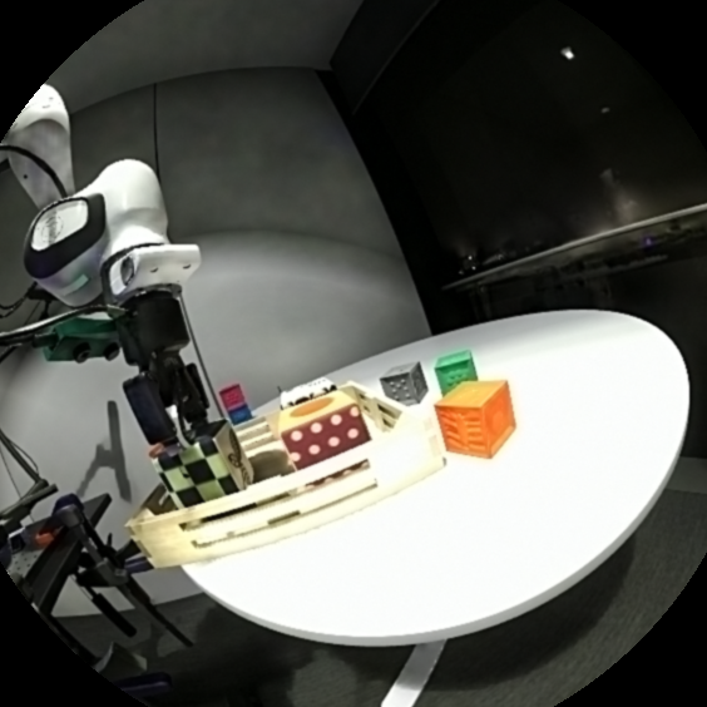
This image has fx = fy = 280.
Q: What depth does the camera see the orange block at pixel (461,414) at?
A: The camera is 23.0 centimetres from the orange block at pixel (461,414).
Q: How far does the spot at (499,463) lie from the point of view of this shot?
A: That's 20.3 centimetres.
Q: Say which is nearer to the lens: the grey block at pixel (413,379) or the spot at (520,474).
A: The spot at (520,474), it seems.
Q: how far between the grey block at pixel (413,379) and the orange block at pixel (461,414)
A: 19.4 centimetres
Q: What's the spatial distance between the spot at (356,637) and the spot at (499,463)?
A: I get 17.2 centimetres.
Q: closest to cam between the spot at (356,637) and the spot at (365,438)?
A: The nearer one is the spot at (356,637).
Q: From this vantage point, how far off is the spot at (354,235)?
A: Around 120.5 centimetres.
